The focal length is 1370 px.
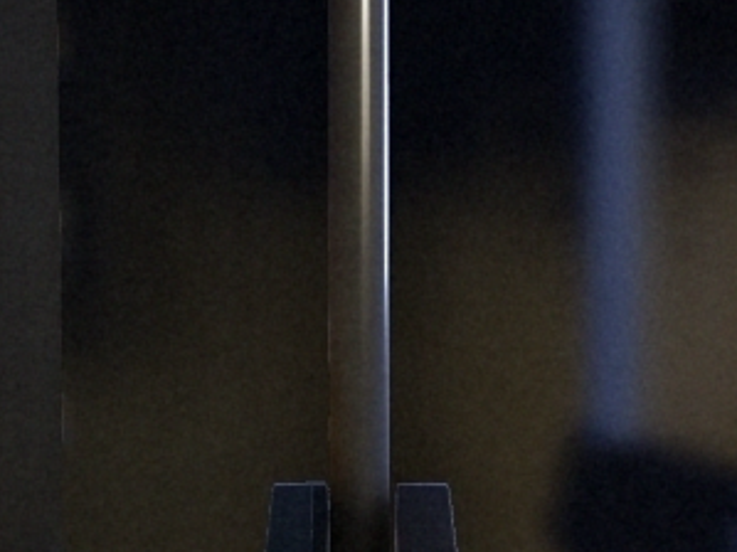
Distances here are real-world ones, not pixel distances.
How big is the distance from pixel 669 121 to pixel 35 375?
23.3cm

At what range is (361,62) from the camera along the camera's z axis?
6.43 inches

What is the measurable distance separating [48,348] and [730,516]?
22.9 centimetres

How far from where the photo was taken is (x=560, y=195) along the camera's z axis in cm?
18.3

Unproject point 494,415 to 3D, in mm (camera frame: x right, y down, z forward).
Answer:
(18, 19, 192)

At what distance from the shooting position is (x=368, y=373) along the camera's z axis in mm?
166

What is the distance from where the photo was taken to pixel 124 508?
0.25 meters

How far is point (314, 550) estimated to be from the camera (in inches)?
6.15

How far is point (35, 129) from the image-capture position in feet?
1.17

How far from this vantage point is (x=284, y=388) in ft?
0.72

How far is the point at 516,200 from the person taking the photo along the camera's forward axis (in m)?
0.19

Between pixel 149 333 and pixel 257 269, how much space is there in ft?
0.10

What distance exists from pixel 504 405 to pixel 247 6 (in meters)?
0.08

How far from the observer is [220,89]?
22.7cm

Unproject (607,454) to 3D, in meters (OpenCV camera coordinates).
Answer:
(0.031, 0.023, 0.180)

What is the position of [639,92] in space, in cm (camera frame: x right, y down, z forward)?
(3.4, -2.3, 17.4)
